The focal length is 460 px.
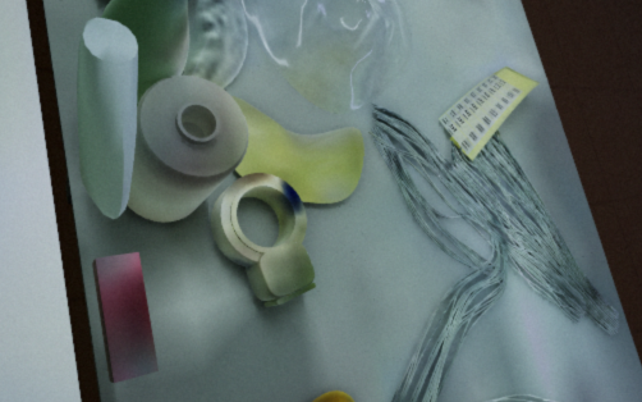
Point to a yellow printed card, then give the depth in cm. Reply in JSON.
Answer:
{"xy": [501, 87], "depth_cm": 79.4}

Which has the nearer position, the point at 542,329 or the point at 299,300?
the point at 299,300

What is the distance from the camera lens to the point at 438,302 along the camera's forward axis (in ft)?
2.052

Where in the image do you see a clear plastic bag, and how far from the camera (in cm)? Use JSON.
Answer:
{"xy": [366, 46], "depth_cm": 64.0}

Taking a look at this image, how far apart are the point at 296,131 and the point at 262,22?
150 mm

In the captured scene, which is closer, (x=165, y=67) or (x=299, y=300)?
(x=165, y=67)

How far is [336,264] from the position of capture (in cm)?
56.3

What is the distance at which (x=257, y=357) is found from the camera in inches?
18.96

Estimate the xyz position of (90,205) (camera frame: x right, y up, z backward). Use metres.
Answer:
(-0.228, -0.004, -0.440)

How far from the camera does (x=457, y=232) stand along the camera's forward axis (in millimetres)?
679

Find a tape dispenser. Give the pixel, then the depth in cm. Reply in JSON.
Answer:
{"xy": [278, 269], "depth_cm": 47.5}

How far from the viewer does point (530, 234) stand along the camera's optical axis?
2.429 feet

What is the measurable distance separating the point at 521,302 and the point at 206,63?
565mm

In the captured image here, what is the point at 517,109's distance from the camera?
83.5cm

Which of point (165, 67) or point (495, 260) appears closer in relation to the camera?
point (165, 67)

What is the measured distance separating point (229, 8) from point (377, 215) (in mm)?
323

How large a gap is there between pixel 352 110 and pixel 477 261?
28.6 centimetres

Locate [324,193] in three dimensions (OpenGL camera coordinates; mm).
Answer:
(4, 9, -564)

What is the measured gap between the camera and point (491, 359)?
2.118 ft

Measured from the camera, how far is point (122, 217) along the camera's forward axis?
1.484ft
